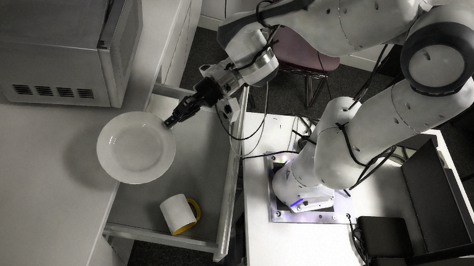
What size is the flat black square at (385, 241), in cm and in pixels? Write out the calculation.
Actual size ≈ 13.3 cm
Edges: (385, 216), (385, 257)
Size in pixels = 257 − 216 = 41 px
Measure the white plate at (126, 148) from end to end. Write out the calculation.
Actual size ≈ 18.8 cm
Edges: (96, 147), (175, 147)
Size in pixels = 175 − 96 = 79 px
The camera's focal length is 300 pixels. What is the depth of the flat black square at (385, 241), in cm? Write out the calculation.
Depth = focal length × actual size ÷ size in pixels = 300 × 13.3 ÷ 41 = 97.3 cm
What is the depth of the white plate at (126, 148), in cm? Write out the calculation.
Depth = focal length × actual size ÷ size in pixels = 300 × 18.8 ÷ 79 = 71.4 cm
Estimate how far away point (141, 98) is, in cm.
92.8
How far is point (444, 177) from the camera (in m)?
0.928
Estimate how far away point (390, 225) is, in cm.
103.2
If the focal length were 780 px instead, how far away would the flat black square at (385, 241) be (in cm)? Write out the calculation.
Depth = focal length × actual size ÷ size in pixels = 780 × 13.3 ÷ 41 = 253.0 cm
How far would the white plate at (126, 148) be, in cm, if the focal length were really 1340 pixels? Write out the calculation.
Depth = focal length × actual size ÷ size in pixels = 1340 × 18.8 ÷ 79 = 318.9 cm
